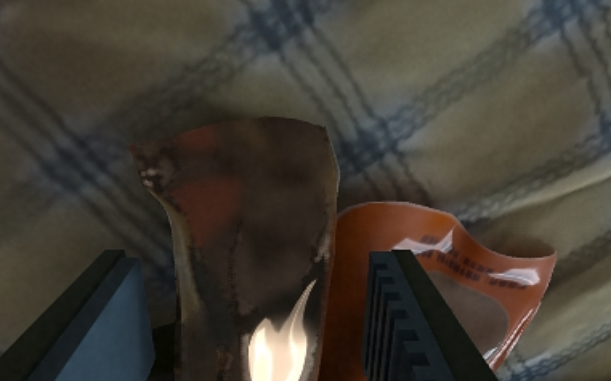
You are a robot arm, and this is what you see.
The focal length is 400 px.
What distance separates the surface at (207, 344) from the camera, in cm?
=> 6.9
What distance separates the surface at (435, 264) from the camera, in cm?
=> 9.5
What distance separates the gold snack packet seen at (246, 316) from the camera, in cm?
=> 6.3
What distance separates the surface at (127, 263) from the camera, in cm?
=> 6.5
